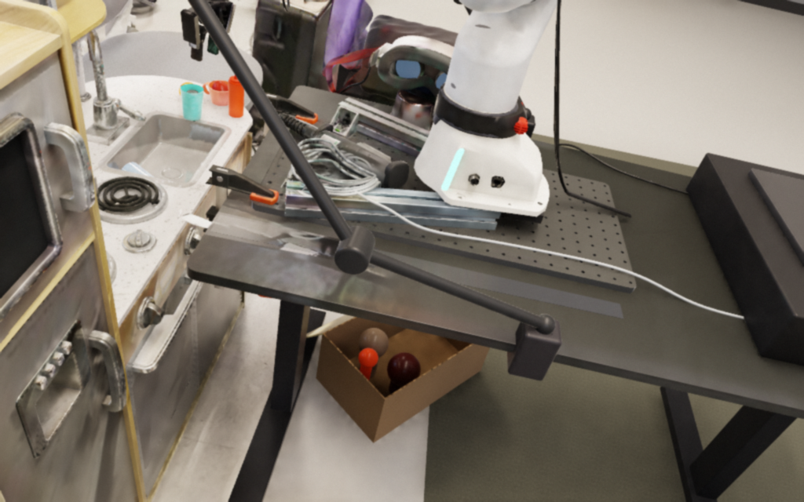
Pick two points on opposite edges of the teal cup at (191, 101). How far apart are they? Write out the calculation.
Physical size ≈ 7.9 cm
Edges: (191, 84), (191, 120)
Size in pixels = 120 - 84 = 36 px
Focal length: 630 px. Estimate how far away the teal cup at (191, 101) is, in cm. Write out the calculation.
Distance from the camera = focal length · physical size / size in pixels = 630 · 7.9 / 36 = 138.2 cm
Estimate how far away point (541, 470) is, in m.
1.499
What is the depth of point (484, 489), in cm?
143.4
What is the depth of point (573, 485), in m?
1.484
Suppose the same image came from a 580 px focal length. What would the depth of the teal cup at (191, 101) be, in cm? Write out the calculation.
Distance from the camera = focal length · physical size / size in pixels = 580 · 7.9 / 36 = 127.3 cm
